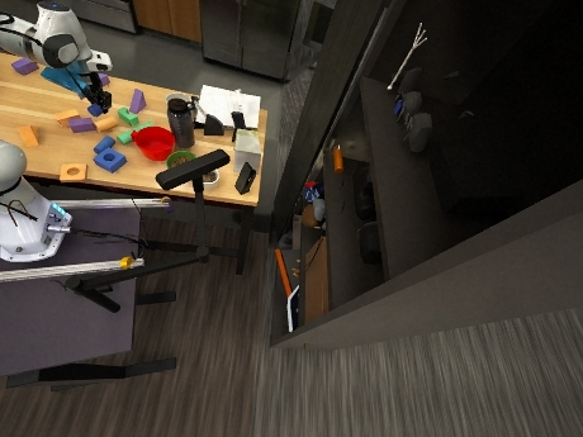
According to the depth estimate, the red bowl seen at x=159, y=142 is 120.1 cm from the camera.
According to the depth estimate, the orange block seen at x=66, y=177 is 102.2 cm from the camera.
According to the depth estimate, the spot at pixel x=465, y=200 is 62.7 cm from the camera.
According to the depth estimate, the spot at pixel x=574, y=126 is 61.4 cm from the camera.
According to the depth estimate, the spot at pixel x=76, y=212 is 108.1 cm from the camera.
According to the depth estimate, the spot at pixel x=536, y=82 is 72.1 cm from the camera.
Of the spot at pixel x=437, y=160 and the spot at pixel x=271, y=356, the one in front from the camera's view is the spot at pixel x=437, y=160.
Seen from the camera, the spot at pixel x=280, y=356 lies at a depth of 184.8 cm.
